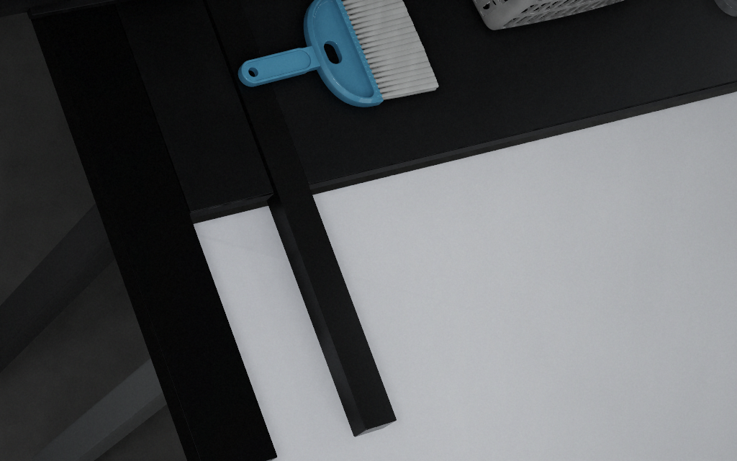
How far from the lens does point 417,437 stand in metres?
2.177

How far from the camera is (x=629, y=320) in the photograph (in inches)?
91.67

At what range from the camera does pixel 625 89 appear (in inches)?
94.16

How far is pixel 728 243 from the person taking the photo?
241.7 centimetres

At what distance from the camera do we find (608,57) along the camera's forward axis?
2.396 meters

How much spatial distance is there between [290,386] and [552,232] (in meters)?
0.353

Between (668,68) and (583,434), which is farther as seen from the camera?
(668,68)

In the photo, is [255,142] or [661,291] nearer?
[255,142]

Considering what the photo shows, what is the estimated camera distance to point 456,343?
223.2 cm

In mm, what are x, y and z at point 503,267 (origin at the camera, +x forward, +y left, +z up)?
(2285, -136, -37)

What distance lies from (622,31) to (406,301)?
1.356ft

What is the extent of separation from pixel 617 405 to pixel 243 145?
466 millimetres

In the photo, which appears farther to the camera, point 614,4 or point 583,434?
point 614,4

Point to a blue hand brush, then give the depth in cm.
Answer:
(388, 55), 226.3 cm

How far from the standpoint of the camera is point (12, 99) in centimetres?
291.4

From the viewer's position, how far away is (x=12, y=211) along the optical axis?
286.2 centimetres

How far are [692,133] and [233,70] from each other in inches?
21.38

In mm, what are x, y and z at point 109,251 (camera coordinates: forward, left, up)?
(2227, 255, -20)
